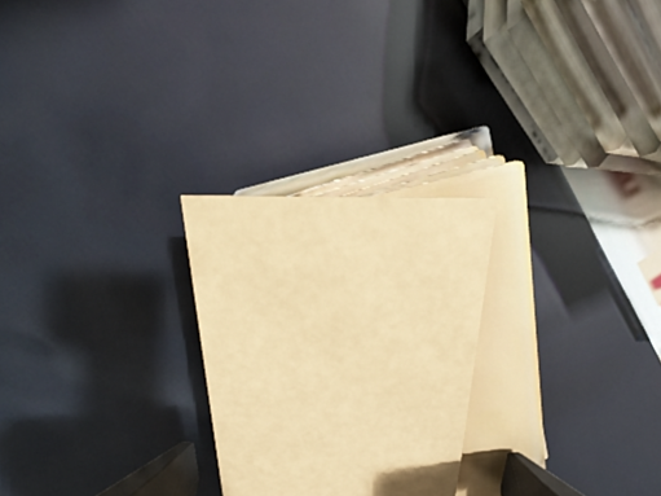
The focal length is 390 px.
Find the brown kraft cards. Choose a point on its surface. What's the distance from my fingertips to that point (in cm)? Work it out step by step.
Where the fingertips would meet: at (349, 466), depth: about 10.5 cm
Brown kraft cards: at (388, 297), depth: about 8.6 cm
Ahead = object depth - fingertip depth = 8.6 - 10.5 = -1.9 cm
Right of the fingertips: about 0.8 cm
Down from the fingertips: about -4.5 cm
Straight-line distance = sqrt(ahead^2 + right^2 + down^2) = sqrt((-1.9)^2 + 0.8^2 + (-4.5)^2) = 4.9 cm
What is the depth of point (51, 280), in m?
0.129
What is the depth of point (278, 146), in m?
0.114
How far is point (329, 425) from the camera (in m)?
0.098
